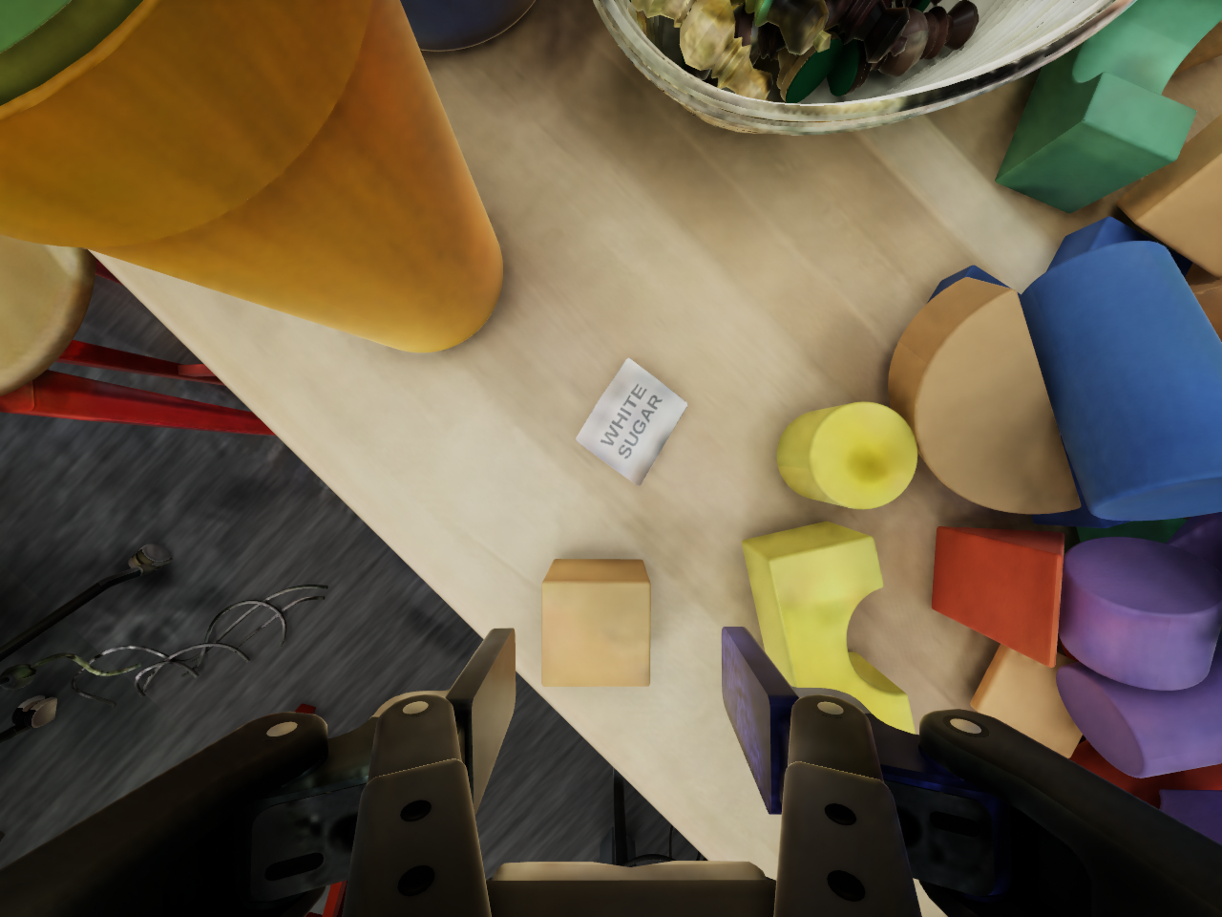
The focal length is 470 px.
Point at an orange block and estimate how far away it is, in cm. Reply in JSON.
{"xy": [604, 647], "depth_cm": 16.3}
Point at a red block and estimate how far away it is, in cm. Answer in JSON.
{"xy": [1005, 565], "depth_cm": 16.3}
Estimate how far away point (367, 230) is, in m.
0.10
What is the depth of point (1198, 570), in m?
0.14
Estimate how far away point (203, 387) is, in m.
1.15
